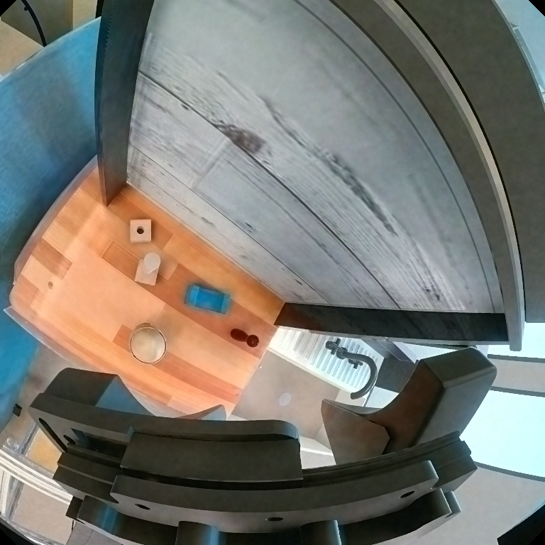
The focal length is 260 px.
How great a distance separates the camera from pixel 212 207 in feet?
0.879

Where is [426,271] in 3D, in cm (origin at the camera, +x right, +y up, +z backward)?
(12.1, 0.1, -17.8)

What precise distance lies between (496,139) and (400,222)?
0.289ft

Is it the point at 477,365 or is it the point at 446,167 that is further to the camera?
the point at 446,167

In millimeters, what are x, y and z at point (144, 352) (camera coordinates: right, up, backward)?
(-147, -91, -260)

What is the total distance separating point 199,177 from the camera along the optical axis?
0.224 meters

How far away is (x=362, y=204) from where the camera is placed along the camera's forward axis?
158mm

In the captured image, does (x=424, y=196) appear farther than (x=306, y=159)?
No

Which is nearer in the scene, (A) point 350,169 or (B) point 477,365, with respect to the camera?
(B) point 477,365

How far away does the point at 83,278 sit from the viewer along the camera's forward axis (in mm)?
286

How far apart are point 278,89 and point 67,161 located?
0.387m

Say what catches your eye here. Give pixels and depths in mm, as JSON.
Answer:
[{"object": "dark red peg", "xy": [253, 342], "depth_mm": 335}, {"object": "pale wooden egg", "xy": [141, 343], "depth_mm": 261}, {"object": "square block", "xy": [135, 223], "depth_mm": 314}, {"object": "blue block", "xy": [200, 294], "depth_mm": 359}]

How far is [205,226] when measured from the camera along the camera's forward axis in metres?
0.327

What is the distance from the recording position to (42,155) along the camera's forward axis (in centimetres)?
22.5

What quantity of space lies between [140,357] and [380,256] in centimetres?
27.4

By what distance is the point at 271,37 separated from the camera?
0.271ft

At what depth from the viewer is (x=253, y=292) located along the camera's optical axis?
0.420 meters

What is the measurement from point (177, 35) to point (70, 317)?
34.5 centimetres
